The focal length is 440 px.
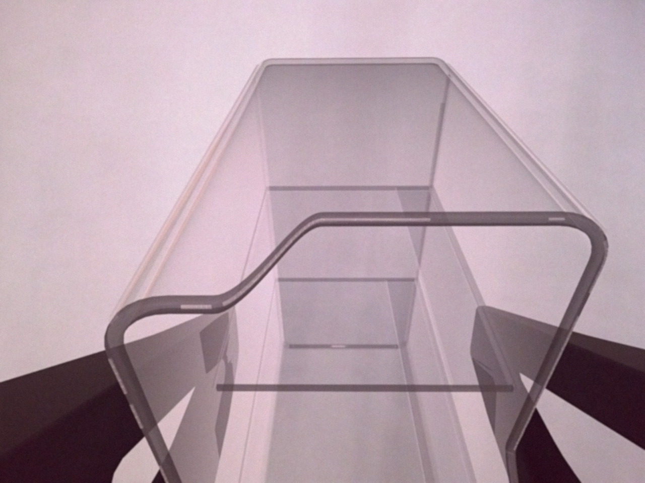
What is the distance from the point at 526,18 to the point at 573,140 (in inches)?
2.74

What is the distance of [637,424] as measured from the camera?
56 millimetres

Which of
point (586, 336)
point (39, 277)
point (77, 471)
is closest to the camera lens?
point (77, 471)

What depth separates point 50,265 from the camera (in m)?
0.217

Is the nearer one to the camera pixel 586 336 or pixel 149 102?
pixel 586 336

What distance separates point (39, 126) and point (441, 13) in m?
0.217

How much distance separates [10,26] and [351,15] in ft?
0.584

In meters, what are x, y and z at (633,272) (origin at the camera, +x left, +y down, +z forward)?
(-0.157, 0.016, 0.221)

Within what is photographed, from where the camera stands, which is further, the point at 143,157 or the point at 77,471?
the point at 143,157

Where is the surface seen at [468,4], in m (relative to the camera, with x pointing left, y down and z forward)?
(-0.078, -0.126, 0.233)

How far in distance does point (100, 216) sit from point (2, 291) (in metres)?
0.059

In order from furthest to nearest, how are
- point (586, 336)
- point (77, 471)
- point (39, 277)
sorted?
1. point (39, 277)
2. point (586, 336)
3. point (77, 471)

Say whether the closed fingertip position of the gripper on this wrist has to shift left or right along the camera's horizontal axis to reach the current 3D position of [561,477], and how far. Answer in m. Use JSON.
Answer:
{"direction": "right", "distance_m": 0.037}

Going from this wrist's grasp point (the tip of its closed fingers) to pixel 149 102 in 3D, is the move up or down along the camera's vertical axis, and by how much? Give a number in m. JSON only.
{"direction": "up", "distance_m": 0.094}

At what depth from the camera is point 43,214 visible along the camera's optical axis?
219 millimetres

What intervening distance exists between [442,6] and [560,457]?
0.224 m

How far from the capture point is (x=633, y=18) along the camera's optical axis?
234 millimetres

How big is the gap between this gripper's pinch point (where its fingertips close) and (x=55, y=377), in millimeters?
71

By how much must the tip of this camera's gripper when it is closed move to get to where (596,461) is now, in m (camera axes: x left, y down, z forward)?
(-0.125, 0.085, 0.101)

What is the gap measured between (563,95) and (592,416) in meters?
0.213

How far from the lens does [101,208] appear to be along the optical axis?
22.0 centimetres

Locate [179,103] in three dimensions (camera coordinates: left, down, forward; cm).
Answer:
(7.4, -7.1, 22.5)

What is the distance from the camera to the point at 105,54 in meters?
0.227

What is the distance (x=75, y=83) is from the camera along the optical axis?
22.6 centimetres

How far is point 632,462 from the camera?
212 mm

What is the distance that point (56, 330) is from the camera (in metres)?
0.214
